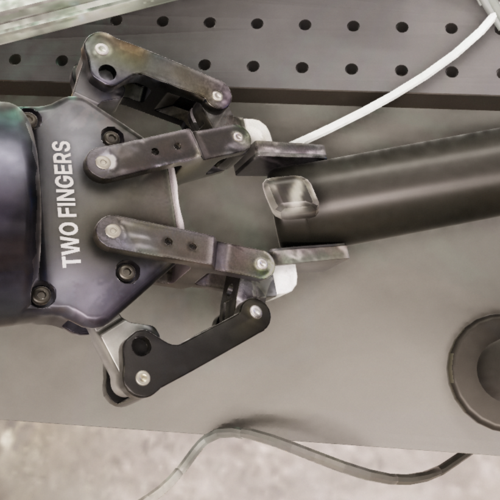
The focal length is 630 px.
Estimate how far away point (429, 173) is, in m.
0.262
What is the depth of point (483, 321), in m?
0.286
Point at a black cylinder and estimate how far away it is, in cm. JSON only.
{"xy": [495, 165], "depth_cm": 26.2}
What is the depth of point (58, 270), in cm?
20.4
